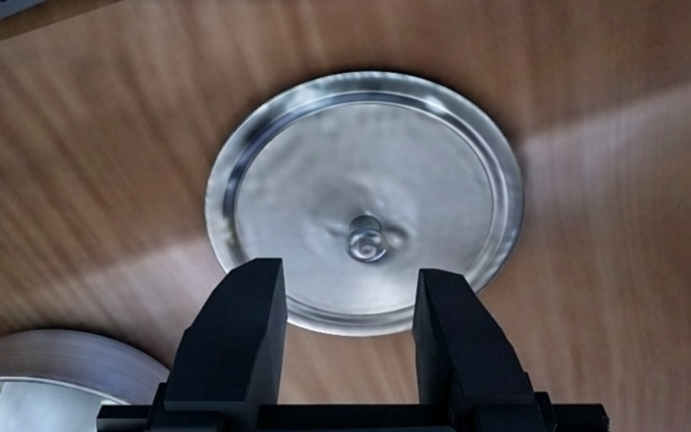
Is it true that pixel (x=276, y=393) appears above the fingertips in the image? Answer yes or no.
No.
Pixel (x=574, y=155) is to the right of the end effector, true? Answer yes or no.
yes
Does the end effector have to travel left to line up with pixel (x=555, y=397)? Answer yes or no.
no
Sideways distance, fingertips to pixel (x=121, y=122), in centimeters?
Around 6 centimeters left.
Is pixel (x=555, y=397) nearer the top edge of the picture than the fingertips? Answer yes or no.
No.
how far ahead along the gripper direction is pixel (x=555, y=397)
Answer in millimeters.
Something like 37 millimeters.
